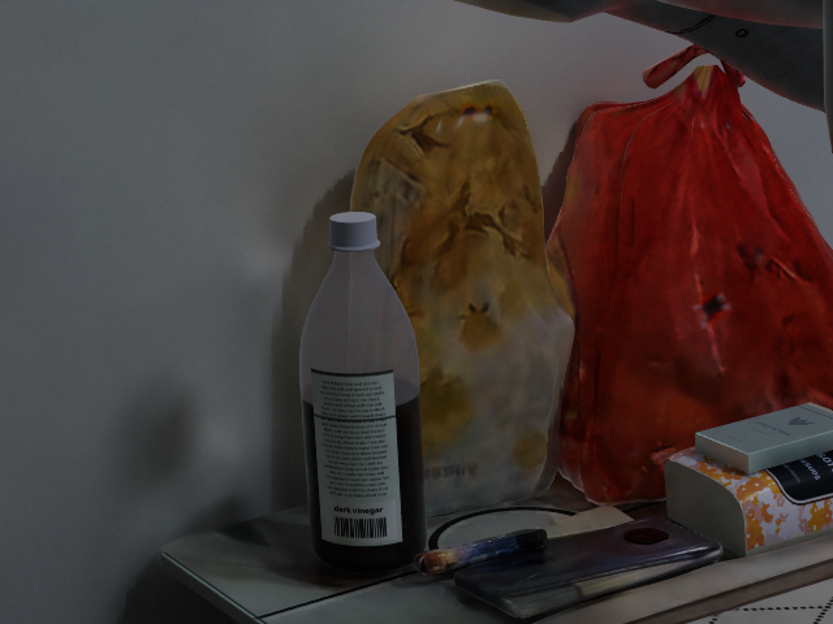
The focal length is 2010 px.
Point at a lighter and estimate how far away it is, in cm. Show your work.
Location: (536, 542)
Endpoints: (415, 565), (546, 536)
Size in the image = sqrt((546 - 415)**2 + (565 - 536)**2) = 134 px
Real size ~ 8.6 cm
Distance from the camera = focal length * real size / size in the image = 2010 * 8.6 / 134 = 129.0 cm
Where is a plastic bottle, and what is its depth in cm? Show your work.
Location: (344, 393)
Endpoints: (351, 211), (369, 573)
Size in the image = sqrt((369 - 351)**2 + (573 - 211)**2) = 362 px
Real size ~ 23.2 cm
Distance from the camera = focal length * real size / size in the image = 2010 * 23.2 / 362 = 128.8 cm
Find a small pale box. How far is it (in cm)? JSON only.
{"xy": [772, 443], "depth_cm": 130.1}
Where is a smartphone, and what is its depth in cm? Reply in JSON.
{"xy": [532, 576], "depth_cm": 124.0}
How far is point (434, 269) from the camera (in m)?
1.335
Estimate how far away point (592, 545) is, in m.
1.287
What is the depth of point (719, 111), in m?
1.406
